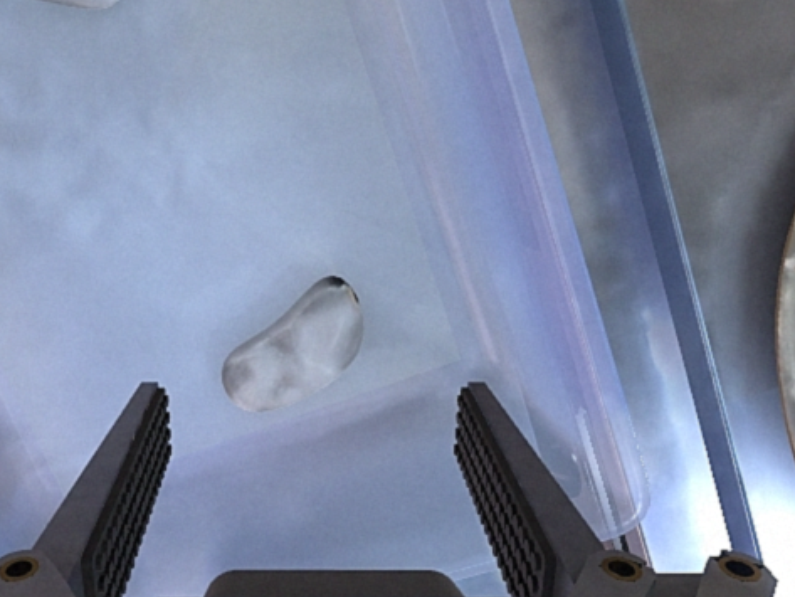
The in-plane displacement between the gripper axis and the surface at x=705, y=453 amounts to 180 millimetres right and 77 millimetres down.
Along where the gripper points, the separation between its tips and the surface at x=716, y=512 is 111 millimetres.
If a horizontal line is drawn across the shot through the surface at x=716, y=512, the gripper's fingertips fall above it.
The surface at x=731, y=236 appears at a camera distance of 292 millimetres.
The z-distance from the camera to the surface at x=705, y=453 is 341 millimetres.
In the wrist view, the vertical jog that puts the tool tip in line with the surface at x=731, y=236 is 26 millimetres up.
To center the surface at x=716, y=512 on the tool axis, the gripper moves 189 millimetres right and 106 millimetres down.
